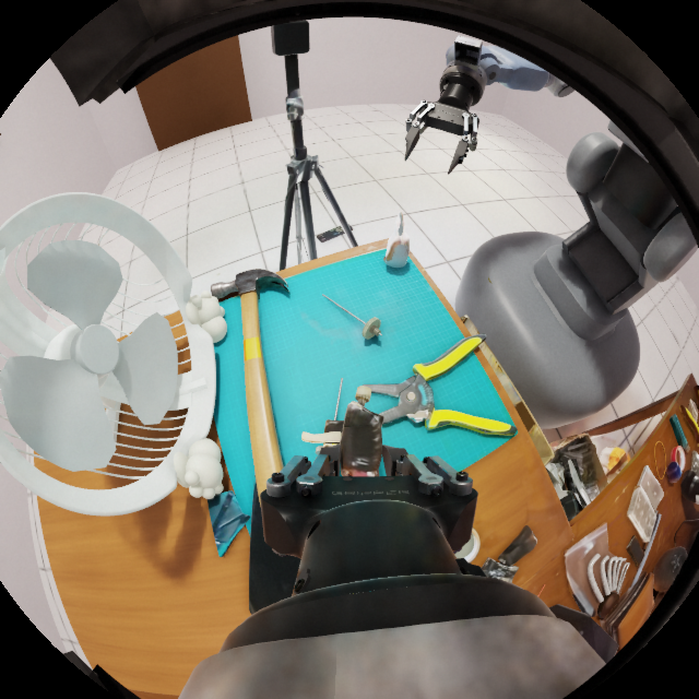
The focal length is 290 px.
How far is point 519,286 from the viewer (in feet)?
1.902

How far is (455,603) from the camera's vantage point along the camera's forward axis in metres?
0.026

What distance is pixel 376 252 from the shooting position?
0.397 meters

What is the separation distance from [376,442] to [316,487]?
109mm

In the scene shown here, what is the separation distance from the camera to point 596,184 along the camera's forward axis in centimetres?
33.4

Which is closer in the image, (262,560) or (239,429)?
(262,560)

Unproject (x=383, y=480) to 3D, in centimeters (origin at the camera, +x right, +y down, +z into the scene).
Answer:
(1.6, 6.2, 12.7)

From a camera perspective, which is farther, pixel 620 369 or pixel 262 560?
pixel 620 369

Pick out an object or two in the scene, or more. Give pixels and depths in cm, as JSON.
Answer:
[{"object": "yellow wire stripper", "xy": [419, 406], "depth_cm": 28.6}, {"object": "clear zip bag", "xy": [578, 559], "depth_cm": 19.9}, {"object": "black tripod", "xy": [291, 45], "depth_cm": 24.4}]

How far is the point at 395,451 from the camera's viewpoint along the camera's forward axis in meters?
0.180

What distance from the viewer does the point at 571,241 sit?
1.649ft

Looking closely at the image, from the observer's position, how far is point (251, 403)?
0.269 m

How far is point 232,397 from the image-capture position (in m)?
0.297

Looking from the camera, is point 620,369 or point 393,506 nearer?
point 393,506

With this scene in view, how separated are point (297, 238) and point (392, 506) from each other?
2.648ft

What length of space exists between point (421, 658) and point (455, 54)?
0.559 meters

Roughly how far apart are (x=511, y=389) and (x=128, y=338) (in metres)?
0.521

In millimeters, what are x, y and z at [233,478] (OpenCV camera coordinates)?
(-118, 131, 256)
